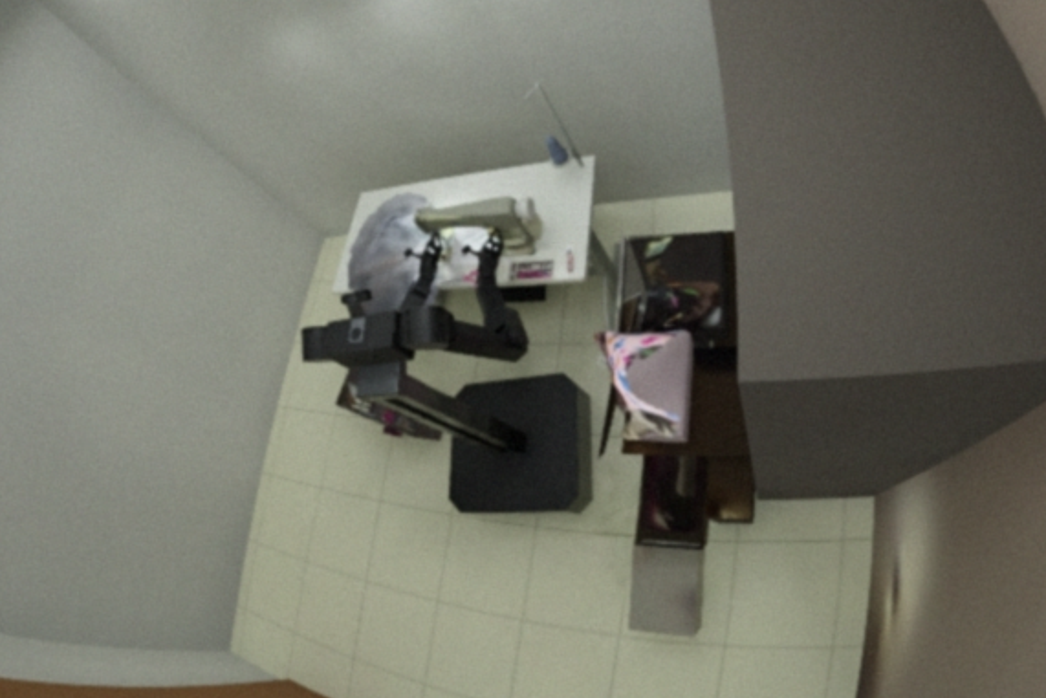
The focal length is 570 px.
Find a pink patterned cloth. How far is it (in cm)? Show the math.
Pixel: (654, 365)
Opposite edges: (642, 333), (642, 439)
Span in the image = 439 - 333 = 106 px
Actual span ≈ 34.8 cm
Depth = focal length · actual span / span in the image = 570 · 34.8 / 106 = 187.1 cm
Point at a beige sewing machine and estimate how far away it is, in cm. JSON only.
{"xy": [477, 217], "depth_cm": 207.9}
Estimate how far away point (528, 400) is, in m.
2.452
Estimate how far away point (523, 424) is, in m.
2.410
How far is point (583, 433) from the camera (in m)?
2.362
